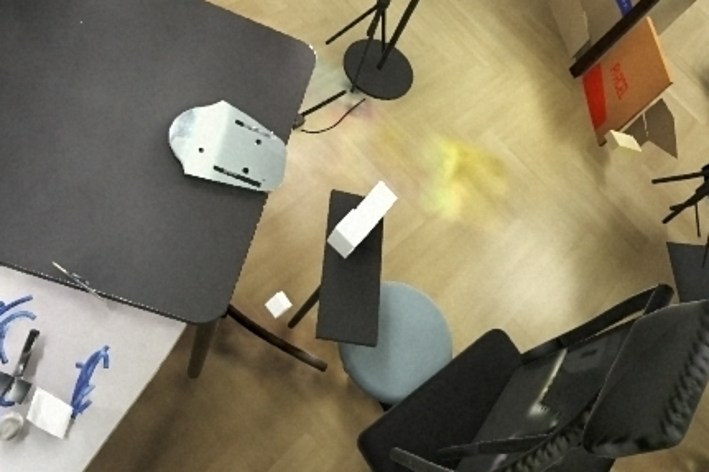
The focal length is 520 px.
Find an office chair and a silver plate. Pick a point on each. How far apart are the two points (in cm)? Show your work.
Office chair: at (561, 407), depth ~ 98.2 cm
Silver plate: at (209, 135), depth ~ 99.8 cm
Difference in the image plane ~ 84.5 cm
Depth difference = 99.8 - 98.2 = 1.6 cm
Straight-line distance = sqrt(difference in the image plane**2 + depth difference**2) = sqrt(84.5**2 + 1.6**2) = 84.5 cm
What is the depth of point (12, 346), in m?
0.789
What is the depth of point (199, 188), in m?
0.967
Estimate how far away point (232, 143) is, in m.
1.006
